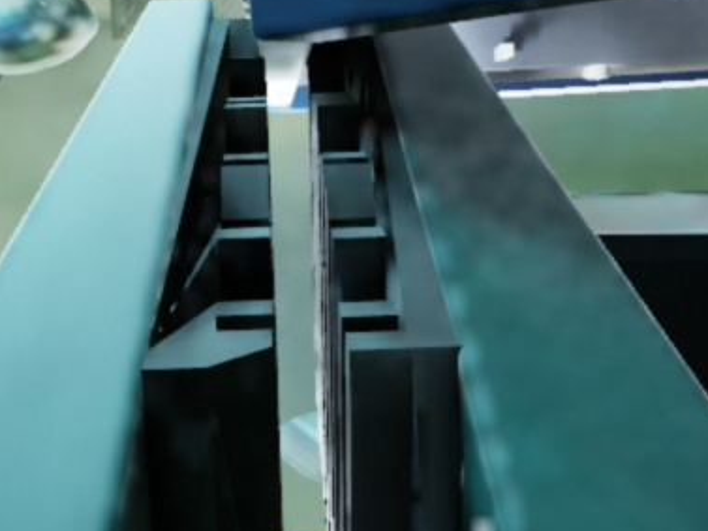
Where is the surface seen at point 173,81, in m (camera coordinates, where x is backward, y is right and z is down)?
(-0.059, -0.009, -0.009)

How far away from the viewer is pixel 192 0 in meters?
0.07

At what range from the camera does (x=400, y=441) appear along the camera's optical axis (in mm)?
38

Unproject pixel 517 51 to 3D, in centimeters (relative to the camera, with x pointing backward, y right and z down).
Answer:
(-14.7, 2.0, -2.7)

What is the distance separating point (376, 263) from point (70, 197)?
0.042 feet

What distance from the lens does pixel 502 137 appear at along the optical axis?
5.2 cm

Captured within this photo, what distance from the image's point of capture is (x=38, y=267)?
0.136ft

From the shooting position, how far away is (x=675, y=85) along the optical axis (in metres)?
0.15

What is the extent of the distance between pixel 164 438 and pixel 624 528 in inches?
0.55

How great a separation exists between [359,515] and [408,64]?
1.14 inches

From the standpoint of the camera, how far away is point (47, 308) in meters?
0.04

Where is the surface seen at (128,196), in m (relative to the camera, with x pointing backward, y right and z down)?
(-0.047, -0.009, -0.003)

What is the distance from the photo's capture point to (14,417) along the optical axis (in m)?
0.03

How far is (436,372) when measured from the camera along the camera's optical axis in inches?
1.45

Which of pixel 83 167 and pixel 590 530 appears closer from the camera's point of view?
pixel 590 530

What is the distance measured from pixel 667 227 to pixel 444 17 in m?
0.42

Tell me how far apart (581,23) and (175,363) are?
0.396 feet

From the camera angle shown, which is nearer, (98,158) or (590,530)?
(590,530)

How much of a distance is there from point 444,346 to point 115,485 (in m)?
0.01

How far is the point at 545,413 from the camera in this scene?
3.3 centimetres
